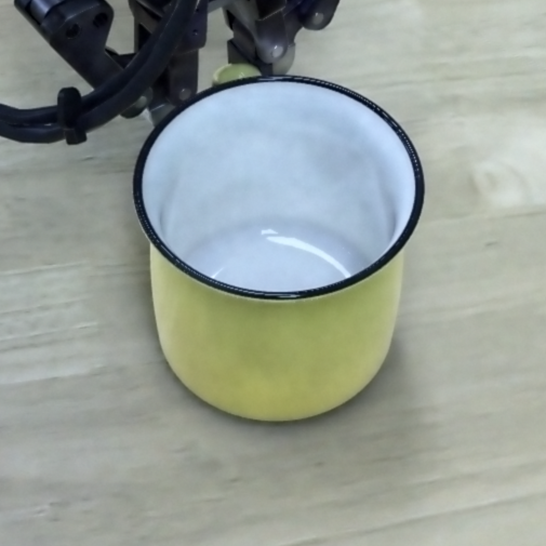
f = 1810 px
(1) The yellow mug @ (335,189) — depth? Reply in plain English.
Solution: The camera is separated from the yellow mug @ (335,189) by 656 millimetres.
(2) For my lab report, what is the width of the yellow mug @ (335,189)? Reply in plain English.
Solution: The span of the yellow mug @ (335,189) from edge to edge is 92 millimetres.
